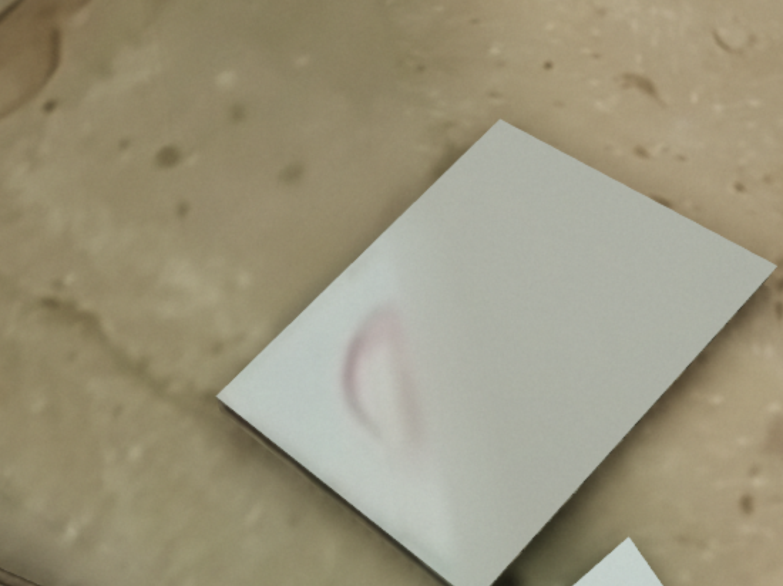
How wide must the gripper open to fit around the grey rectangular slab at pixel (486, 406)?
12.8 cm
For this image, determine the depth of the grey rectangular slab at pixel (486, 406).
42.7 cm
